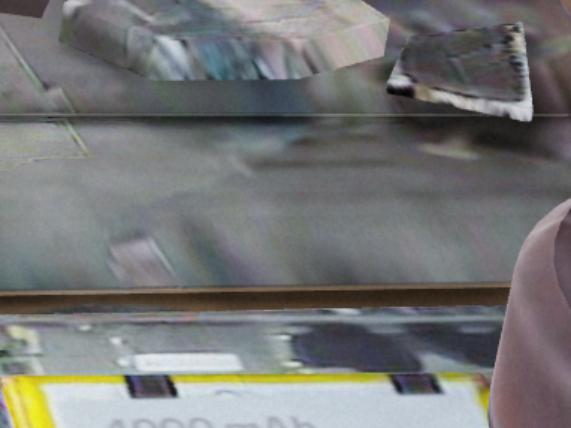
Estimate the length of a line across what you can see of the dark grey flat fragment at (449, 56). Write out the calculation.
True size ≈ 2.7 cm
Edges: (402, 47), (529, 73)
Size in pixels = √((529 − 402)² + (73 − 47)²) = 130 px
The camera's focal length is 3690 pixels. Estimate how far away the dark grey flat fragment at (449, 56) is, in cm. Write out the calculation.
Depth = focal length × true size / size in pixels = 3690 × 2.7 / 130 = 76.6 cm
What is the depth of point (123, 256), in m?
0.732
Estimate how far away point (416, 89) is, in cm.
75.8
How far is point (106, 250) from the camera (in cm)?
73.0
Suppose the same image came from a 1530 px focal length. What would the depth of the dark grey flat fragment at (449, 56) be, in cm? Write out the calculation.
Depth = focal length × true size / size in pixels = 1530 × 2.7 / 130 = 31.8 cm
